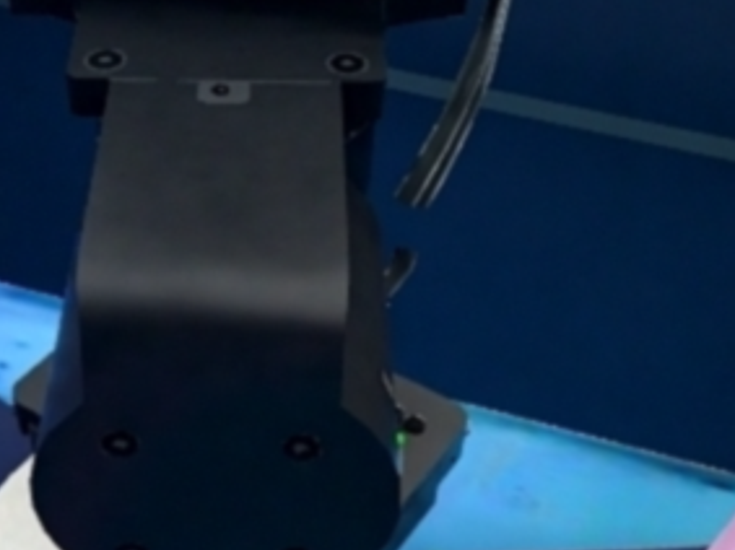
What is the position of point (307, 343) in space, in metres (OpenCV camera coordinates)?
(-0.008, 0.009, 0.163)

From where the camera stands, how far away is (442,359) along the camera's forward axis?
1544 mm

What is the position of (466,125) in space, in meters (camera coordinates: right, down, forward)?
(0.016, -0.024, 0.213)

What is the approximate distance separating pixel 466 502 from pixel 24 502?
0.613ft

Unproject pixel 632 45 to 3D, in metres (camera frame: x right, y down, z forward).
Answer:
(0.404, -0.350, 2.024)

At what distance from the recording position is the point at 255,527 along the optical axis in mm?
188

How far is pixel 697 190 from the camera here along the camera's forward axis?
1796mm

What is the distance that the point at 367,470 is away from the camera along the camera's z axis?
18.0cm

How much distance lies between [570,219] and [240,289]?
1.605m

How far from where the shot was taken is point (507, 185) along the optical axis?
1777mm

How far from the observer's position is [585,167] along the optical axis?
1.815 m

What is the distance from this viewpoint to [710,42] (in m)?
2.040

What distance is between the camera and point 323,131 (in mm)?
185

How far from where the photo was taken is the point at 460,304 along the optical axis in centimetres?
161.1
